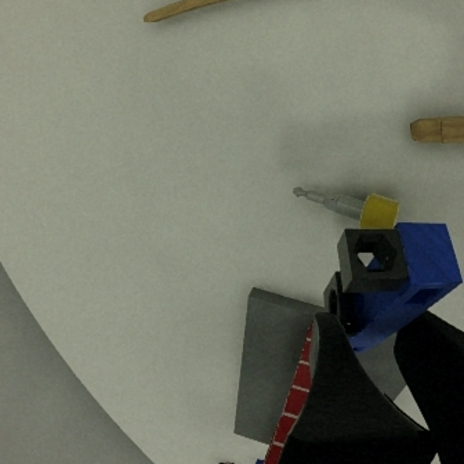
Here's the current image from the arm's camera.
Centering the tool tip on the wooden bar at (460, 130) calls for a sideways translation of 0.04 m right.
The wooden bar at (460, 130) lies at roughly 0.12 m from the camera.
